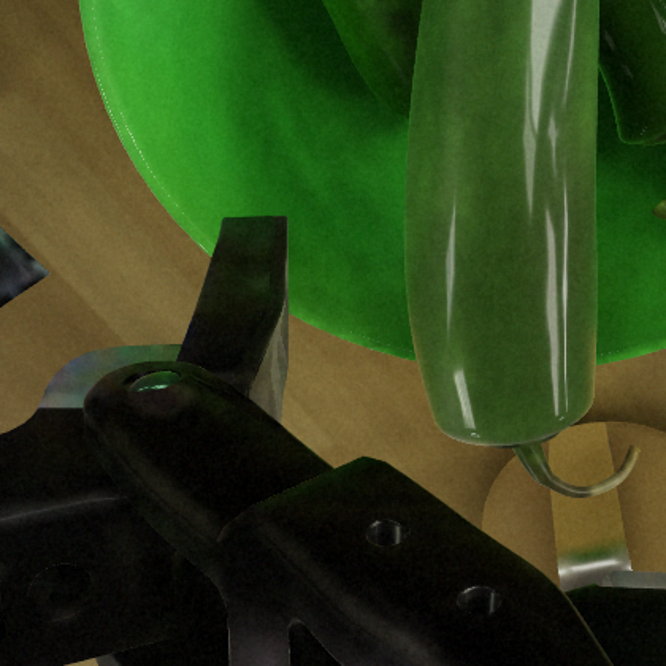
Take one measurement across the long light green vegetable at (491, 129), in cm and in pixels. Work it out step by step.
Real size ~ 3.5 cm
Edges: (407, 136), (597, 121)
Size in the image = sqrt((597 - 407)**2 + (136 - 121)**2) = 191 px
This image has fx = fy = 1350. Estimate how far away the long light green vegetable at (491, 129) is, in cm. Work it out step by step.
Distance from the camera = focal length * real size / size in the image = 1350 * 3.5 / 191 = 24.7 cm
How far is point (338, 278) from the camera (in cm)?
28.2
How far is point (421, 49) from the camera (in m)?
0.249
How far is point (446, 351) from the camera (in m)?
0.247
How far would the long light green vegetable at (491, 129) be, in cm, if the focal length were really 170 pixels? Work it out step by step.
Distance from the camera = focal length * real size / size in the image = 170 * 3.5 / 191 = 3.1 cm
